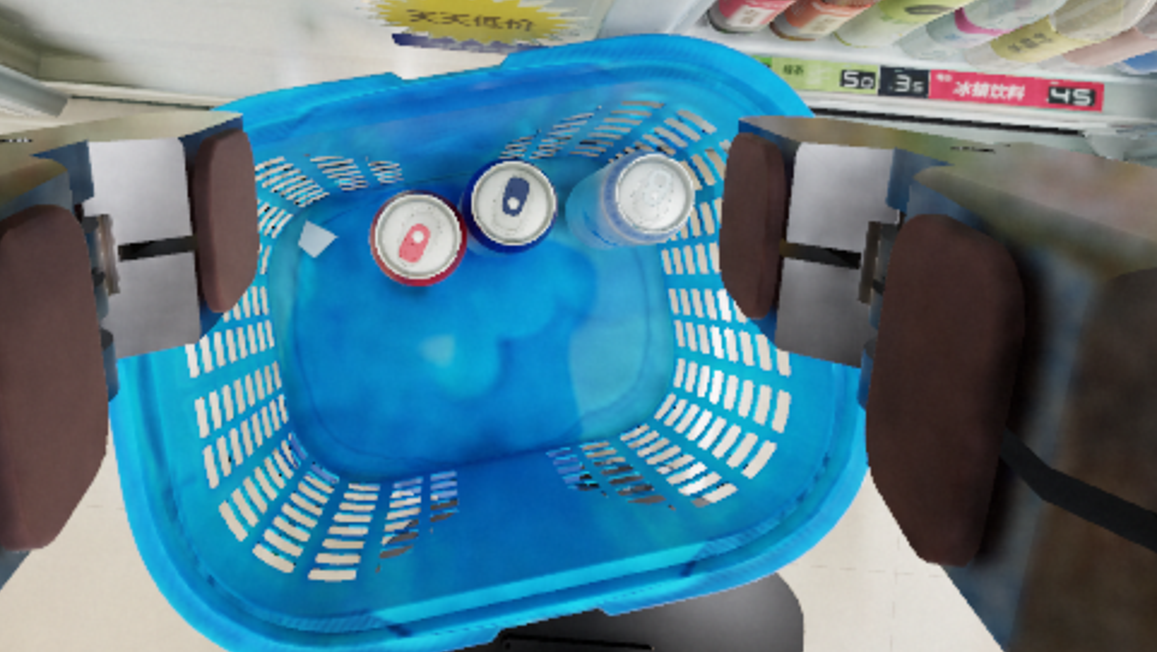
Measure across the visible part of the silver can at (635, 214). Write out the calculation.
Real span ~ 6.3 cm
Opposite edges: (610, 163), (651, 245)
Span in pixels = sqrt((651 - 610)**2 + (245 - 163)**2) = 92 px
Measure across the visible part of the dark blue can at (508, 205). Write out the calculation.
Real span ~ 6.3 cm
Opposite edges: (496, 159), (520, 252)
Span in pixels = sqrt((520 - 496)**2 + (252 - 159)**2) = 96 px
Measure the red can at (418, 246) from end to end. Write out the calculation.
Real span ~ 6.3 cm
Opposite edges: (418, 190), (418, 286)
Span in pixels = 286 - 190 = 96 px
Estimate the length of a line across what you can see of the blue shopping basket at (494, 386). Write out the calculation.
Real span ~ 30.3 cm
Opposite edges: (426, 77), (525, 622)
Span in pixels = sqrt((525 - 426)**2 + (622 - 77)**2) = 554 px
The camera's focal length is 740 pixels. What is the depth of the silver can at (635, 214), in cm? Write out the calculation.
Distance = focal length * real span / span in pixels = 740 * 6.3 / 92 = 50.7 cm
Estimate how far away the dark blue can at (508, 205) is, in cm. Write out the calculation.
Distance = focal length * real span / span in pixels = 740 * 6.3 / 96 = 48.6 cm
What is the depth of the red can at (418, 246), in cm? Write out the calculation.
Distance = focal length * real span / span in pixels = 740 * 6.3 / 96 = 48.6 cm
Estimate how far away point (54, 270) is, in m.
0.070
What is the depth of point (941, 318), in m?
0.064
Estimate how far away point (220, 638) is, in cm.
38.5
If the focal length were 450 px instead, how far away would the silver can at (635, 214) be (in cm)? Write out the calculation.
Distance = focal length * real span / span in pixels = 450 * 6.3 / 92 = 30.8 cm
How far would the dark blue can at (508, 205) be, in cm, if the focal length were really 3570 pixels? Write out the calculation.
Distance = focal length * real span / span in pixels = 3570 * 6.3 / 96 = 234.3 cm
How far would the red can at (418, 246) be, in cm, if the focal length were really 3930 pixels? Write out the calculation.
Distance = focal length * real span / span in pixels = 3930 * 6.3 / 96 = 257.9 cm
